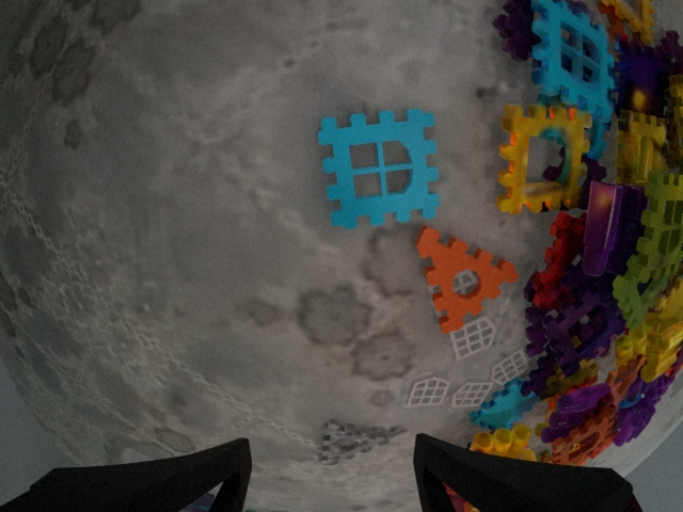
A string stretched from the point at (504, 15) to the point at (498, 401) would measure 225 millimeters.
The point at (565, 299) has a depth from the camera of 137 millimeters.
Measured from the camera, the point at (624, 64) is 91 millimeters away.
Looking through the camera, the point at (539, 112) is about 98 millimeters away.
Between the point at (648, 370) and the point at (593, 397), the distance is 91 millimeters.
